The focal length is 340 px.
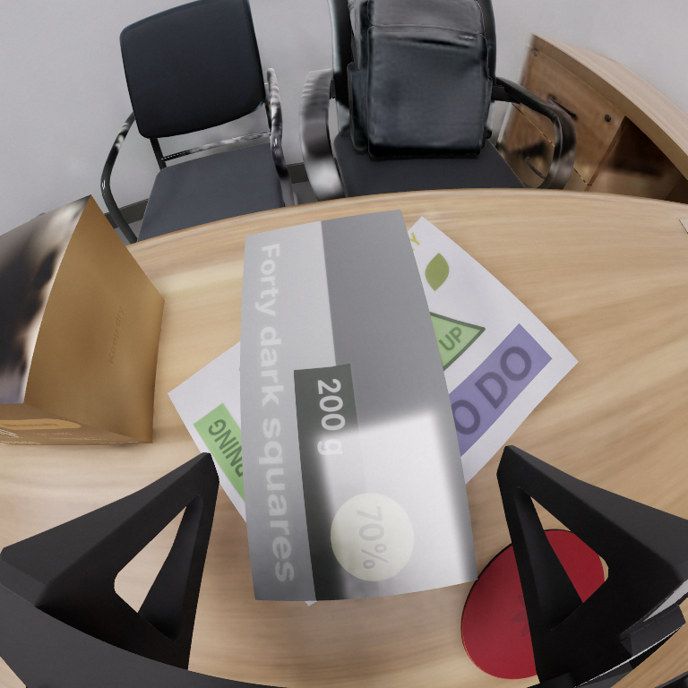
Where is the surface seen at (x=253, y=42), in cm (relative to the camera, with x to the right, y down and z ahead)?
(-24.2, -80.3, 64.7)

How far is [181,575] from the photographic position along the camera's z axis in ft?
0.256

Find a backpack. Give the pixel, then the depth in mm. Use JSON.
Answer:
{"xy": [417, 75], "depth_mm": 598}

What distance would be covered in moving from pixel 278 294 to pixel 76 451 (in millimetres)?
174

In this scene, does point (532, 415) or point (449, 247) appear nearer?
point (532, 415)

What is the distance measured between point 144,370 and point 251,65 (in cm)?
93.9

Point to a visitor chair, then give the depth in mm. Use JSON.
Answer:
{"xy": [171, 75], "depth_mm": 668}

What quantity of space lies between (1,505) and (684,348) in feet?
1.791

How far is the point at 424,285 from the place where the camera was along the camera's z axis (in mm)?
203

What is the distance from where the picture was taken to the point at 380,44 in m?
0.538

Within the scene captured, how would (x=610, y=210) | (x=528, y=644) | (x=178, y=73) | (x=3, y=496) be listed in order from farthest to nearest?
(x=178, y=73) > (x=610, y=210) > (x=3, y=496) > (x=528, y=644)

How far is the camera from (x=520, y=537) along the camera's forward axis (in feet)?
0.280

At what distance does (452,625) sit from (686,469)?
0.645 feet

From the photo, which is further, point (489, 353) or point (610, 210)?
point (610, 210)

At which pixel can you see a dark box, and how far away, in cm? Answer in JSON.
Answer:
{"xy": [329, 452], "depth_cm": 9.5}

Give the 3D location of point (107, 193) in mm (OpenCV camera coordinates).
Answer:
(-582, -371, 650)

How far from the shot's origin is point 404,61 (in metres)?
0.571

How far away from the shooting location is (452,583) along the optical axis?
3.02 inches

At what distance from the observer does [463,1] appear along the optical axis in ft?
1.497

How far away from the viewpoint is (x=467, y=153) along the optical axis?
2.485ft
